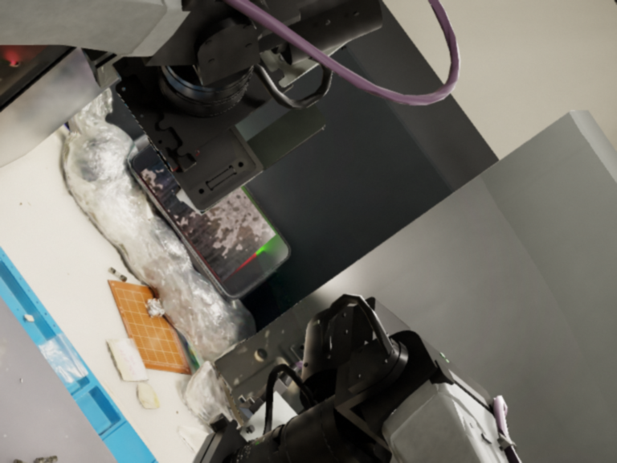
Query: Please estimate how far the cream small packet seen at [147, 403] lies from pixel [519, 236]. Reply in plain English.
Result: Straight-line distance, the cream small packet seen at [147, 403] to pixel [519, 236]: 1.2 feet.
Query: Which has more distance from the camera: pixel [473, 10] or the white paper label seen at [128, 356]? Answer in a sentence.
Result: Between the white paper label seen at [128, 356] and pixel [473, 10], the object deeper in the scene is pixel [473, 10].
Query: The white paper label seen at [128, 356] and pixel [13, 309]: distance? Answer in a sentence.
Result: The distance of the white paper label seen at [128, 356] from pixel [13, 309] is about 0.4 feet.
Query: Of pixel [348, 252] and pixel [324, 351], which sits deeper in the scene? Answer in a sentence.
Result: Out of pixel [348, 252] and pixel [324, 351], the one further from the camera is pixel [348, 252].
